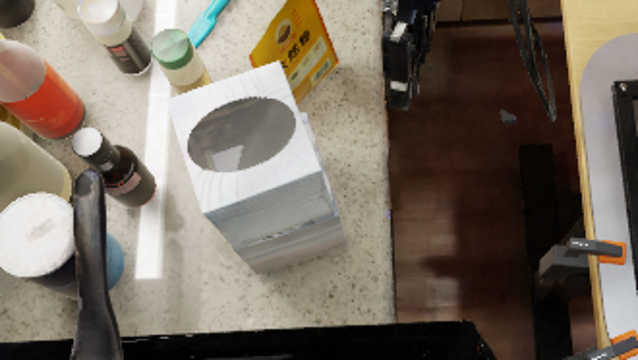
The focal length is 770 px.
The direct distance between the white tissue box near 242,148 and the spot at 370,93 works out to thirty-two centimetres.
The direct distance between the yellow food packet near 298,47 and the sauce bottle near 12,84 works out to thirty centimetres.
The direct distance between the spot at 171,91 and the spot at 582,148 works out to fifty-three centimetres.
